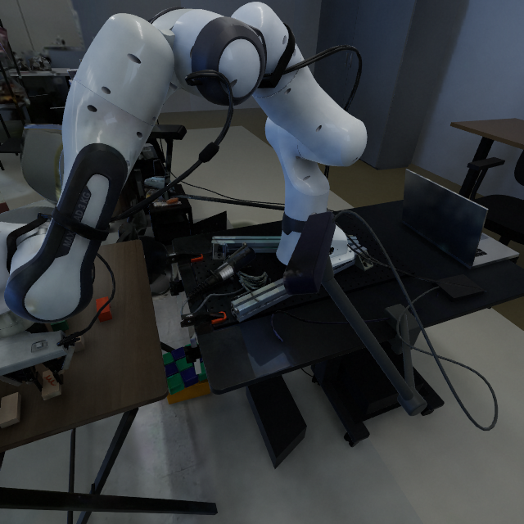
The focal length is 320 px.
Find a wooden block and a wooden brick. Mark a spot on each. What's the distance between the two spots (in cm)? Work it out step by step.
Wooden block: pixel (6, 415), depth ≈ 59.9 cm
Wooden brick: pixel (52, 390), depth ≈ 61.5 cm
Offset in the image plane ≈ 8.6 cm
Depth offset = 61.5 − 59.9 = 1.6 cm
Straight-line distance = √(offset in the image plane² + depth offset²) = √(8.6² + 1.6²) = 8.7 cm
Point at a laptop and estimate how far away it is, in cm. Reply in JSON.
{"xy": [451, 219], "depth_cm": 96.6}
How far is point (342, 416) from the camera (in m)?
1.238
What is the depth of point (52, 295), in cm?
41.5
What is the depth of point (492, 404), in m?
1.399
